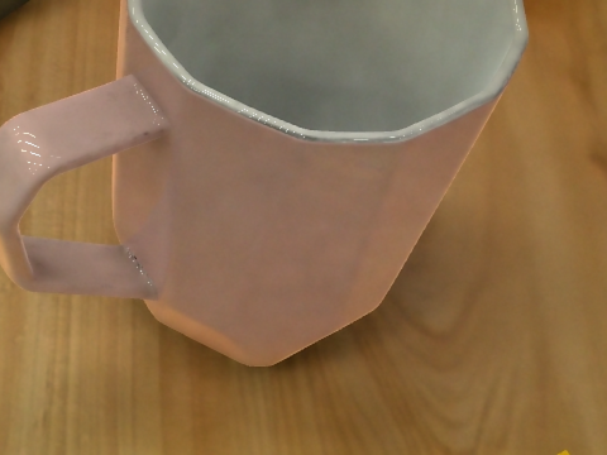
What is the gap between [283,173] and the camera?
240 millimetres

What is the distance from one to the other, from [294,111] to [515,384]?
9.6 cm

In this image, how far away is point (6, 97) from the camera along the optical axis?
1.199 ft

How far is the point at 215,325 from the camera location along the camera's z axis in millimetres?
295

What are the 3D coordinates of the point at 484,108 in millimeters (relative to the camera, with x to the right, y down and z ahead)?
(35, -23, 246)

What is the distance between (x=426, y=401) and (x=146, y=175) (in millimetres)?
111

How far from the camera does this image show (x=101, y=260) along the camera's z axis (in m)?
0.289

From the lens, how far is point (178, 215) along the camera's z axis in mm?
266

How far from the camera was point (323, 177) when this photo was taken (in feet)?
0.791

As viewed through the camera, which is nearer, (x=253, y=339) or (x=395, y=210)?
(x=395, y=210)

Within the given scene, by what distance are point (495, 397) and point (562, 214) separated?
0.069 meters

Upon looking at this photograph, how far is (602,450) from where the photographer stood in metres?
0.337

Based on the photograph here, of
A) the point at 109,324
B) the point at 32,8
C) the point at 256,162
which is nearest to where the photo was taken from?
the point at 256,162

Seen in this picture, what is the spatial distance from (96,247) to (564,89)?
18.4 centimetres

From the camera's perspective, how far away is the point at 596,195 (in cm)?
38.7

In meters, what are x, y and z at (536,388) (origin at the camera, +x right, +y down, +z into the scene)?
(0.064, 0.044, 0.344)

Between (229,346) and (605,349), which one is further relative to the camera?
(605,349)
